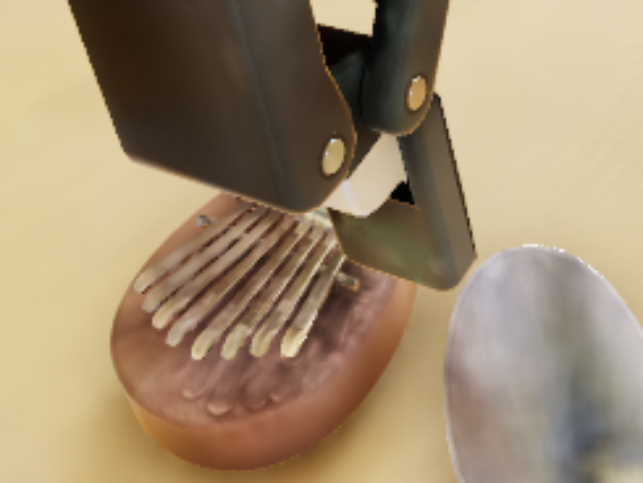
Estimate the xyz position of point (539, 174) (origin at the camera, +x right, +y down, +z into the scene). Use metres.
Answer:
(0.047, -0.014, 0.296)

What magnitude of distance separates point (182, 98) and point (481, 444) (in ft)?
0.377

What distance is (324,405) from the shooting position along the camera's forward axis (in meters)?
0.259

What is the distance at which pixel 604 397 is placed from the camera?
0.249 meters

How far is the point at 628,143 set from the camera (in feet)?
0.970

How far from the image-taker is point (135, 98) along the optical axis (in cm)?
16.2

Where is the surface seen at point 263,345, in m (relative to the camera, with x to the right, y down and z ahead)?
(-0.010, 0.019, 0.253)

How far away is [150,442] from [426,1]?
134 mm

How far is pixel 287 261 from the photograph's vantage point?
0.887ft

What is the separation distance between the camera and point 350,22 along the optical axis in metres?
0.341

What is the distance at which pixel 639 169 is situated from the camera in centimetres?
29.0

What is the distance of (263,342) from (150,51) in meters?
0.107

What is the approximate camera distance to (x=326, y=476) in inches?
10.28
